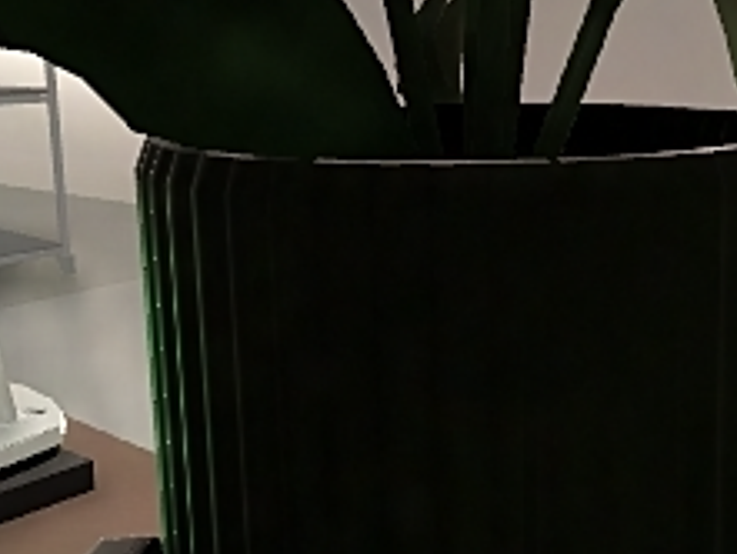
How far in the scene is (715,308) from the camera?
120 millimetres

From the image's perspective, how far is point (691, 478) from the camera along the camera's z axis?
0.406ft

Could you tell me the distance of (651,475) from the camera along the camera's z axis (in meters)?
0.12

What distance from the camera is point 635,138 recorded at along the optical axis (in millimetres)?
187

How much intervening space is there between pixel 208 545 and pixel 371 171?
5.4 cm

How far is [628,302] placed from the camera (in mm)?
116

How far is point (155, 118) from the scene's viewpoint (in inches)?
5.07

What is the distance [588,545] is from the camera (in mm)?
122

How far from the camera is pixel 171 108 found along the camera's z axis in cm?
12.9

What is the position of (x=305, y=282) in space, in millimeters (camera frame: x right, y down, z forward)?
(-6, 0, 121)

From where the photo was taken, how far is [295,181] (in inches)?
4.71

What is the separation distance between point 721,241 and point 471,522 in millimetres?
42

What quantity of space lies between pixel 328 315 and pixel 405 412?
0.043 feet

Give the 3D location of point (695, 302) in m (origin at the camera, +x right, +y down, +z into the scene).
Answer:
(0.037, 0.003, 0.119)

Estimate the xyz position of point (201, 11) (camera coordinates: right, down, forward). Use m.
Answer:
(-0.018, -0.030, 0.128)
